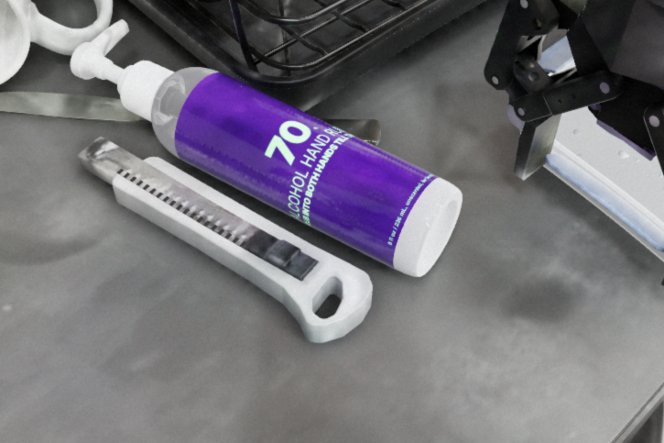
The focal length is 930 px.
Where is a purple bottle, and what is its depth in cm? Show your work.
Pixel: (392, 212)
Edge pixels: (156, 92), (448, 238)
Size in pixels = √((448 - 156)² + (238 - 92)²) = 326 px
Physical size ≈ 15.6 cm
Depth = focal length · physical size / size in pixels = 930 · 15.6 / 326 = 44.5 cm
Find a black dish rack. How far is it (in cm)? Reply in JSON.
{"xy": [341, 2], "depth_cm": 42.7}
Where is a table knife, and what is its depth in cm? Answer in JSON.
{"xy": [93, 107], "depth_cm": 48.9}
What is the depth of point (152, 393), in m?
0.401
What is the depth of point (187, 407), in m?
0.399
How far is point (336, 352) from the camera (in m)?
0.419
